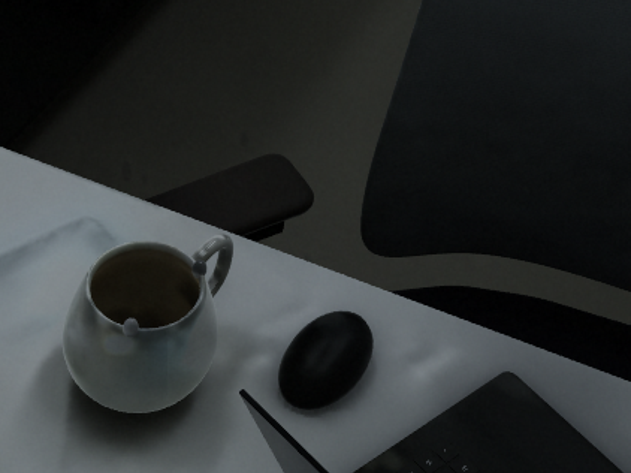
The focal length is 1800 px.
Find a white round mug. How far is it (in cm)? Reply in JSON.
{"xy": [123, 334], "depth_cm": 126.4}
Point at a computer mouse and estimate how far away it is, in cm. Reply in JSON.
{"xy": [340, 346], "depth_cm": 135.6}
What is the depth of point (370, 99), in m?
2.68
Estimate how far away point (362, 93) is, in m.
2.69
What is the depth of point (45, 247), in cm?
144.6
